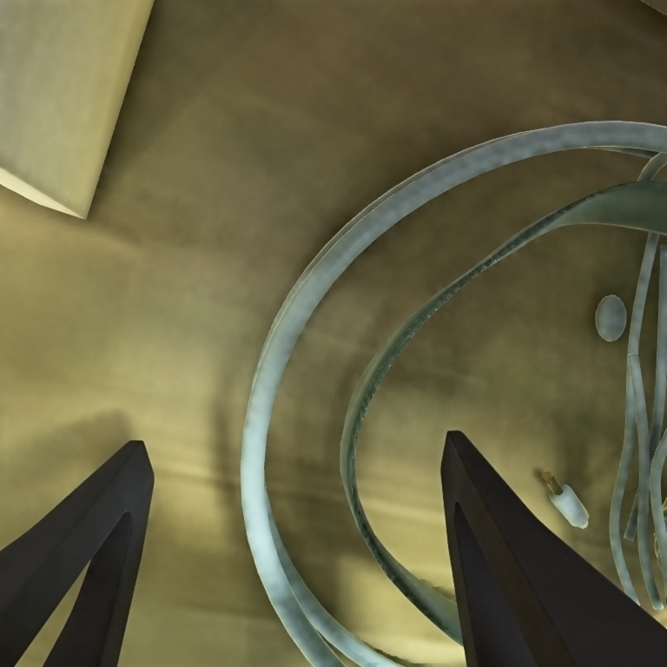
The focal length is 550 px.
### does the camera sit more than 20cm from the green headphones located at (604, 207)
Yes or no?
No

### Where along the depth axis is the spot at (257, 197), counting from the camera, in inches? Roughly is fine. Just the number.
6

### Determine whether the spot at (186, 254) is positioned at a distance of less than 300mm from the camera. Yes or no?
Yes

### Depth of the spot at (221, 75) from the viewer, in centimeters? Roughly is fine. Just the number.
15

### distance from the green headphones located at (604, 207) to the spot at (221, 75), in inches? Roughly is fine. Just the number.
4

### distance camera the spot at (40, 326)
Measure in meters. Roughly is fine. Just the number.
0.14

